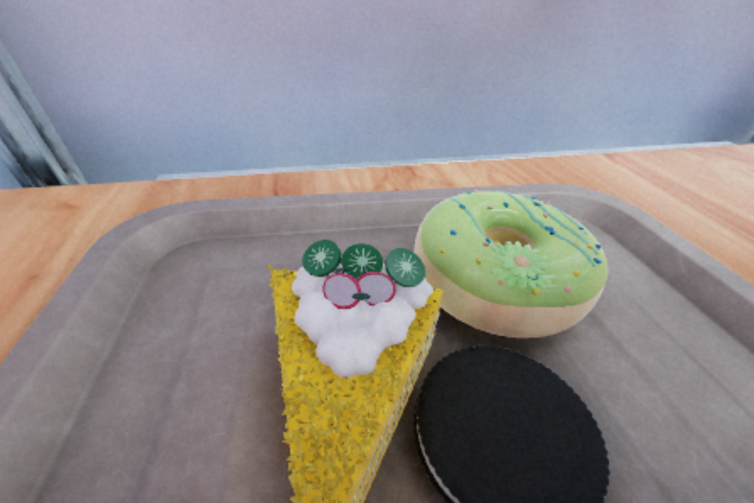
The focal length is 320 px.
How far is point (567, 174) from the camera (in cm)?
22.4
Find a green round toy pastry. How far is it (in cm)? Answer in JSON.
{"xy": [495, 262], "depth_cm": 10.1}
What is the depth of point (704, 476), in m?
0.09
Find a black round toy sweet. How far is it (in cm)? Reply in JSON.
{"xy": [547, 471], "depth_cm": 7.4}
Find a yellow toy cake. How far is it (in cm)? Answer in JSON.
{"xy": [334, 338], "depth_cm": 7.3}
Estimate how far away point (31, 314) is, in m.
0.12
